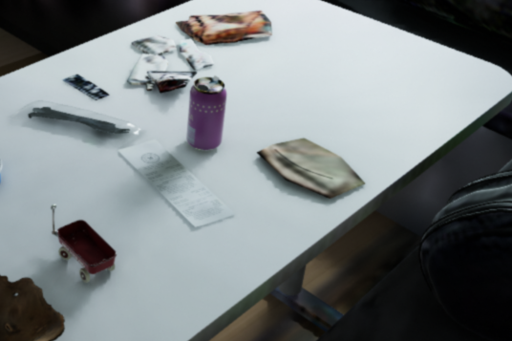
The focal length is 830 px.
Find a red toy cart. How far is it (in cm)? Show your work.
Location: (87, 254)
Edge pixels: (62, 257), (92, 228)
Apparent size = sqrt((92 - 62)^2 + (257 - 228)^2) = 42 px
Real size ≈ 6.2 cm
Distance from the camera = focal length * real size / apparent size = 830 * 6.2 / 42 = 122.5 cm
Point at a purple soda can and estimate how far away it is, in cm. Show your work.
Location: (214, 102)
Edge pixels: (203, 149), (209, 77)
Apparent size = sqrt((209 - 203)^2 + (149 - 77)^2) = 72 px
Real size ≈ 13.0 cm
Distance from the camera = focal length * real size / apparent size = 830 * 13.0 / 72 = 149.9 cm
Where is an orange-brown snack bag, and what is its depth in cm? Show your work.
Location: (229, 31)
Edge pixels: (183, 31), (271, 24)
Apparent size = sqrt((271 - 183)^2 + (31 - 24)^2) = 88 px
Real size ≈ 21.3 cm
Distance from the camera = focal length * real size / apparent size = 830 * 21.3 / 88 = 200.9 cm
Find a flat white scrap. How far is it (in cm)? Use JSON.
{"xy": [140, 74], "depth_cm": 171.0}
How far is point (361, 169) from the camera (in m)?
1.469
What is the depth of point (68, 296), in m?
1.169
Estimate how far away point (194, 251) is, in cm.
126.2
